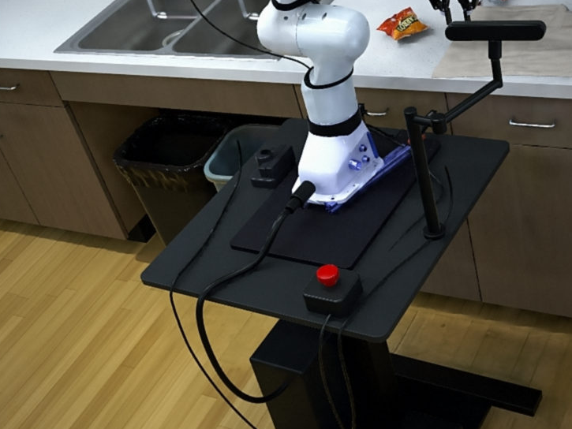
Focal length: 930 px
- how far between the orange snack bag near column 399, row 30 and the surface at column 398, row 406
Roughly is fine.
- My estimate is 1.0 m.
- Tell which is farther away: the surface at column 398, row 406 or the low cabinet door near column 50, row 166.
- The low cabinet door near column 50, row 166 is more distant.
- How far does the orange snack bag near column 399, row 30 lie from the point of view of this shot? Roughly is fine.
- Depth: 2.4 m.
